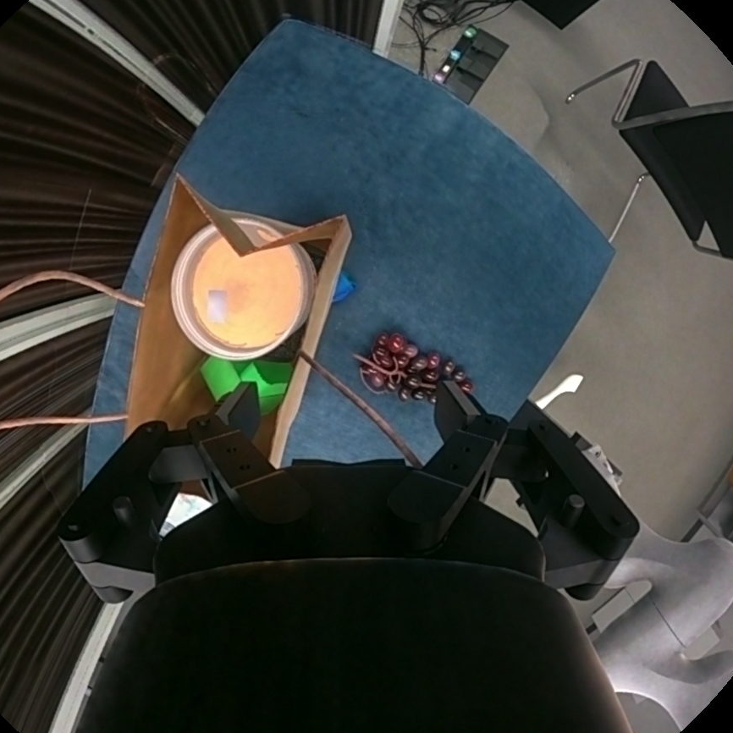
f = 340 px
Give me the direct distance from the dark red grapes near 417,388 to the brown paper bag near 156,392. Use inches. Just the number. 12.1
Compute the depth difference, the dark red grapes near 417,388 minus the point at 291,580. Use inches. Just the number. 15.9
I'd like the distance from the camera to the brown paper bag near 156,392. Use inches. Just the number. 8.6
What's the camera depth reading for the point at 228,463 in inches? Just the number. 2.9
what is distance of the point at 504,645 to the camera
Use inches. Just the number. 0.8
